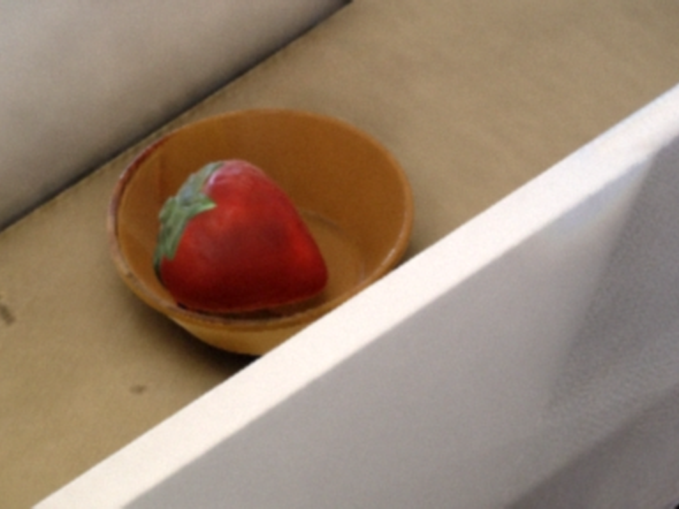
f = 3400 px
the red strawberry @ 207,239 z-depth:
33.4 inches.
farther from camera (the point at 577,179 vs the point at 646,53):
The point at 646,53.
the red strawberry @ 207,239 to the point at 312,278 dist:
1.3 inches.
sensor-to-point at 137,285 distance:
33.5 inches.
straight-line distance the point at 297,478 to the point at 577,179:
3.8 inches.
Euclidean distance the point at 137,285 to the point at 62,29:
3.0 inches.
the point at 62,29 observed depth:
34.8 inches.
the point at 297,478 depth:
30.4 inches.
